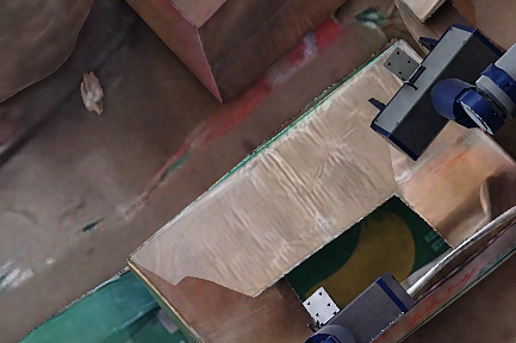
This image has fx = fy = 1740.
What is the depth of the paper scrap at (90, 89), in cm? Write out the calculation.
True size ≈ 5.8 cm
Opposite edges: (85, 72), (99, 114)
Size in pixels = √((99 - 85)² + (114 - 72)²) = 44 px
Distance from the camera = focal length × true size / size in pixels = 1740 × 5.8 / 44 = 229.4 cm
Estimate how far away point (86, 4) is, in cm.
222.1
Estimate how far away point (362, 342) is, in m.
1.729
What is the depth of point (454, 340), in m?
2.232
